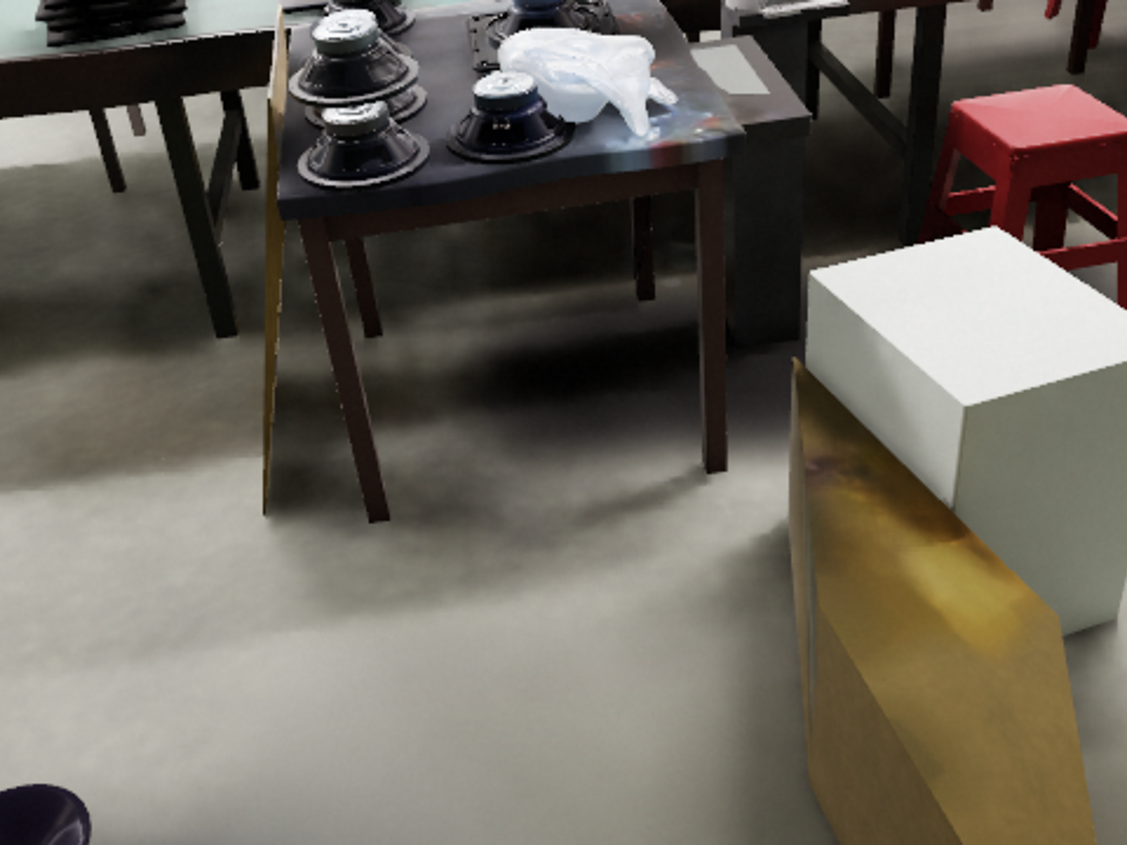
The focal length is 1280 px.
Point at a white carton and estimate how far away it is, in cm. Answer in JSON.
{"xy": [1003, 440], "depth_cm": 171.7}
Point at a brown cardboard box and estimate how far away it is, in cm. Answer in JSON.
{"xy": [954, 712], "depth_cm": 144.8}
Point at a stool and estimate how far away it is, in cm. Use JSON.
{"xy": [1062, 120], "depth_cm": 258.6}
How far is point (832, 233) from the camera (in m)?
3.194
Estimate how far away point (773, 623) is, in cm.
206.8
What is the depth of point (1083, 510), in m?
1.852
